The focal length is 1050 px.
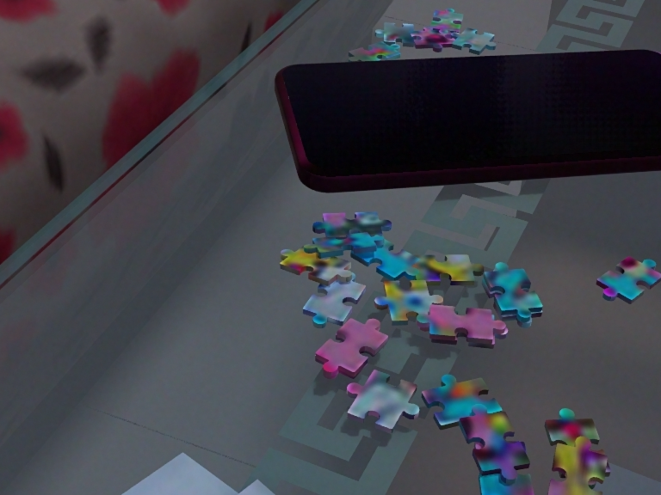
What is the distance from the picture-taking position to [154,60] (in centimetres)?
62.3

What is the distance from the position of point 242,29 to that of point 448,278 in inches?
16.96

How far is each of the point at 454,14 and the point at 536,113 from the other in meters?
0.10

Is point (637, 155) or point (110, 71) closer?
point (637, 155)

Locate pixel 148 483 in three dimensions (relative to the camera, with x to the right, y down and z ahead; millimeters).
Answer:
(-46, 60, 266)

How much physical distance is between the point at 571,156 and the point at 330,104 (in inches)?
3.65

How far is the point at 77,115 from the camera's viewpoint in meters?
0.56

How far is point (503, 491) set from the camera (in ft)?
0.88

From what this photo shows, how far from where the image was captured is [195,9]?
26.01 inches

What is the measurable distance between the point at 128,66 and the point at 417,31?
0.665 ft

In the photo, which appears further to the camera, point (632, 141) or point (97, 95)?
point (97, 95)

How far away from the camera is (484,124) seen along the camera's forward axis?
394mm

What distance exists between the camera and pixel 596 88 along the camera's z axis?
1.377 ft

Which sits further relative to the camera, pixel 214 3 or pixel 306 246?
pixel 214 3

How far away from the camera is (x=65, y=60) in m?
0.56

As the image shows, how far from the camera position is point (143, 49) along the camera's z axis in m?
0.61

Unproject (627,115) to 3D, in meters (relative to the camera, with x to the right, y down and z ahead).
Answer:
(0.115, -0.051, 0.404)
